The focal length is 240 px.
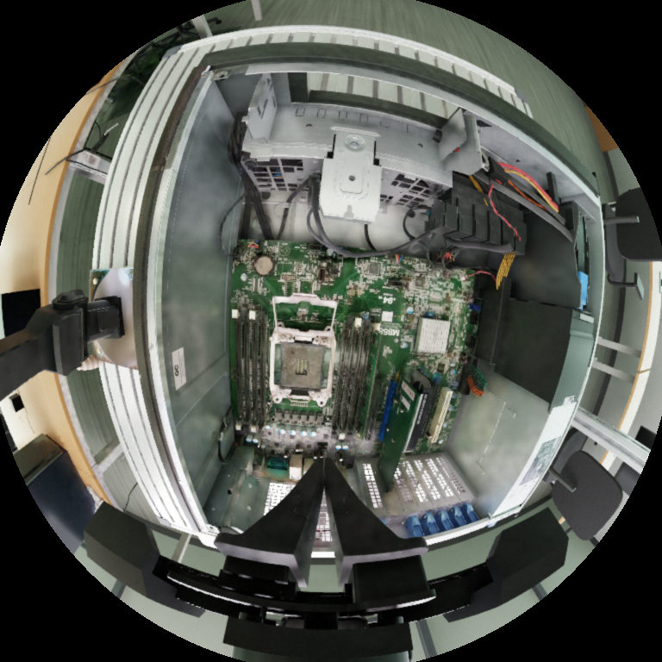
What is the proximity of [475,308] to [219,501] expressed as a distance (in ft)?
1.268

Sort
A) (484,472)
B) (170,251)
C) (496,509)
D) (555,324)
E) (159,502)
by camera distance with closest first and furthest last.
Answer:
(170,251), (555,324), (496,509), (484,472), (159,502)

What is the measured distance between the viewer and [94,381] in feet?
3.493

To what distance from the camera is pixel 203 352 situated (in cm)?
20.3

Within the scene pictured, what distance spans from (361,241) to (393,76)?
0.622ft

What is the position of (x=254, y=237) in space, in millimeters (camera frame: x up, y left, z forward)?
(112, 91, 257)

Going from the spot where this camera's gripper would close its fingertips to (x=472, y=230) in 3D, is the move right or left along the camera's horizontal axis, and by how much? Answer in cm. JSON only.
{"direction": "right", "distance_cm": 14.1}

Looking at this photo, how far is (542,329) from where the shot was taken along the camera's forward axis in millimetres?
171

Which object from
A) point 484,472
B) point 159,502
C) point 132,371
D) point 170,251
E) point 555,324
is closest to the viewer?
point 170,251

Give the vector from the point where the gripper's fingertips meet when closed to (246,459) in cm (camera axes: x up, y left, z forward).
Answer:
(-9.6, 11.0, 14.8)

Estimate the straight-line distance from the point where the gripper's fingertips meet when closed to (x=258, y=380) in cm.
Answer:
17.8

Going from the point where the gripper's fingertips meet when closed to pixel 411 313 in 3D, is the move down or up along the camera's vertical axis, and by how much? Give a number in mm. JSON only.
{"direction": "up", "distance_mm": 97}

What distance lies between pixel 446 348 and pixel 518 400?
0.387ft

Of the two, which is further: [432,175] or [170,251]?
[432,175]

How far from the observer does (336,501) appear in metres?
0.078

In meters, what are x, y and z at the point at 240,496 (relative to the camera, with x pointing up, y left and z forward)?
(-0.198, 0.109, 0.219)

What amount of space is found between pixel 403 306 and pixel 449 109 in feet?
1.180

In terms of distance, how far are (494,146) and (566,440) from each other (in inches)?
71.14

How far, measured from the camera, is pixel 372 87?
0.222 m

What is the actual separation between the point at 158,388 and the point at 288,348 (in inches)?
6.44

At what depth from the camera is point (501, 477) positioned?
192 mm

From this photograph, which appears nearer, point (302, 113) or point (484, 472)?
point (302, 113)

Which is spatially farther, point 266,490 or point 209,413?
point 266,490

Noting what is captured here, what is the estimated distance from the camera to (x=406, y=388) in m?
0.245

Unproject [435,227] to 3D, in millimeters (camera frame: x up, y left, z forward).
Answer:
(99, -101, 196)

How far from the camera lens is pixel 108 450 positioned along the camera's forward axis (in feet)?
1.690

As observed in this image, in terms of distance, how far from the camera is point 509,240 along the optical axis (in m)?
0.188
